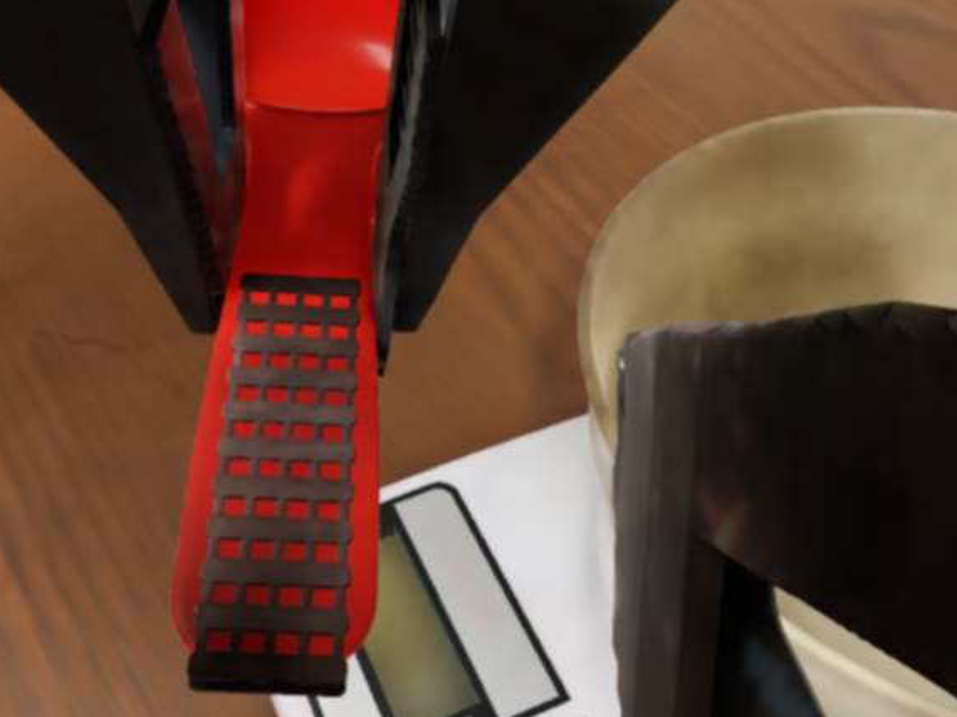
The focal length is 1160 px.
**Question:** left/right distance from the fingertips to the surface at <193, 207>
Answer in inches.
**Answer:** 0.5in left.

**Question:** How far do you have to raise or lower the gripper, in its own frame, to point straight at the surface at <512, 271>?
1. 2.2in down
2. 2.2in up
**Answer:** 1

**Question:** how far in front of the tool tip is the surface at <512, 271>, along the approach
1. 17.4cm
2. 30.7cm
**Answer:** 2

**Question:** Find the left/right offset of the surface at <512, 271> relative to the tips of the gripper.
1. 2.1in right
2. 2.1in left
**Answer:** 1

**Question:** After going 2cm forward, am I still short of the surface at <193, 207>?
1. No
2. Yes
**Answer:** 2

